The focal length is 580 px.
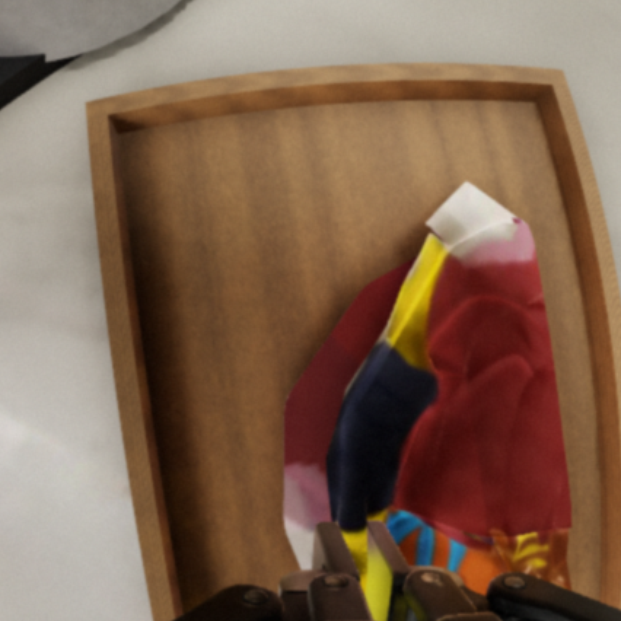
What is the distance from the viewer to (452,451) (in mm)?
170

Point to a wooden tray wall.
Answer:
(596, 284)

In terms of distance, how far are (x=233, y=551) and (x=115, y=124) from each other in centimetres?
16.7

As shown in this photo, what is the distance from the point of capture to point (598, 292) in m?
0.209

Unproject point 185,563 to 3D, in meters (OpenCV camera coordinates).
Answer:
(-0.045, 0.091, 0.192)

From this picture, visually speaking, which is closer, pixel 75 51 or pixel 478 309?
pixel 478 309

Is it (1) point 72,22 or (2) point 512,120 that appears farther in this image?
(2) point 512,120

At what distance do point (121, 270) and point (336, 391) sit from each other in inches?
3.28

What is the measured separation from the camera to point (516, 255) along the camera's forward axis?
20.1 cm

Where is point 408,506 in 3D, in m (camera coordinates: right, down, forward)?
(0.030, 0.057, 0.162)

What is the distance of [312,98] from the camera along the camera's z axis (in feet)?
0.709

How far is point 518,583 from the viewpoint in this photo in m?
0.110

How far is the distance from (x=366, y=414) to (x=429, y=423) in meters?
0.020

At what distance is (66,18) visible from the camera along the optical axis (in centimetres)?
19.7

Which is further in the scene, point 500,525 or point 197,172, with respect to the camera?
point 197,172

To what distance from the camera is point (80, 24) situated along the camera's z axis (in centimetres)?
20.2

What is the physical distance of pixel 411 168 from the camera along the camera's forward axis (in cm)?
22.2

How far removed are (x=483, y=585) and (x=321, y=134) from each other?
0.171 metres
